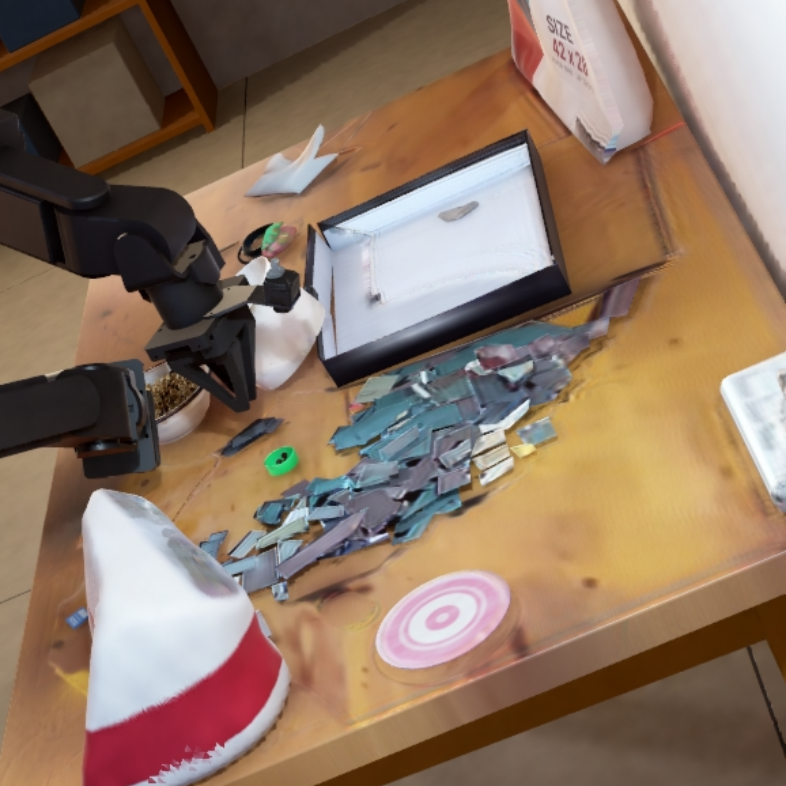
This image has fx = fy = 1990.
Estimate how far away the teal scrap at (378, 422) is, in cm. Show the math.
Real size ≈ 7.6 cm
Endpoints: (335, 446), (410, 405)
Size in pixels = √((410 − 335)² + (446 − 405)²) = 85 px
Distance = focal length × real size ÷ size in pixels = 1990 × 7.6 ÷ 85 = 177.9 cm
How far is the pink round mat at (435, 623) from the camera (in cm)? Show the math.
Real size ≈ 10.7 cm
Endpoints: (378, 652), (508, 587)
Size in pixels = √((508 − 378)² + (652 − 587)²) = 145 px
Distance = focal length × real size ÷ size in pixels = 1990 × 10.7 ÷ 145 = 146.8 cm
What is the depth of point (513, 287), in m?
1.781
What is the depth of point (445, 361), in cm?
178.8
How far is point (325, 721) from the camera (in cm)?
142.6
